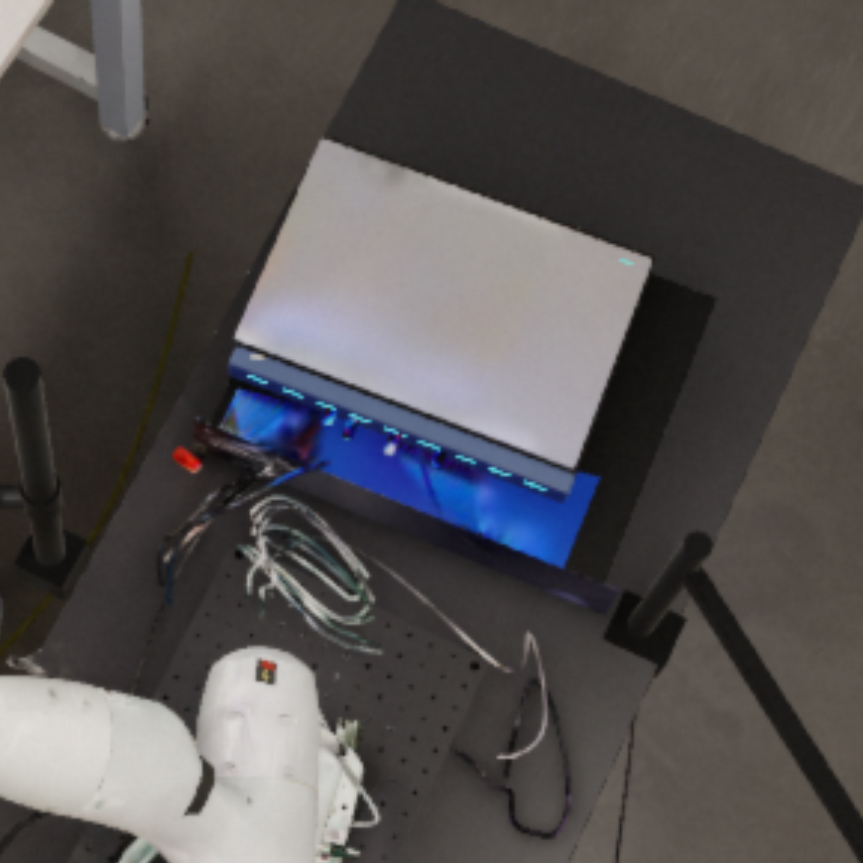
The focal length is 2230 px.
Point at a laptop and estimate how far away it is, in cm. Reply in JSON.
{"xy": [406, 251], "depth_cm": 240.9}
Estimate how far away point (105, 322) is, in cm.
332.9
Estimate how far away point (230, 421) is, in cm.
238.2
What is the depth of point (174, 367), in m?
3.31
